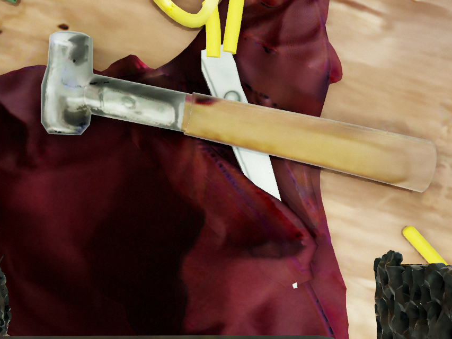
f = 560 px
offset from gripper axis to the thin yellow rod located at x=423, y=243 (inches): 5.6 right, then 2.8 down
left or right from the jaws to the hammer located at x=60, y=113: left
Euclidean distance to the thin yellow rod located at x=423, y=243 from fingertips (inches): 10.8
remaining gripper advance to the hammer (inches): 8.0
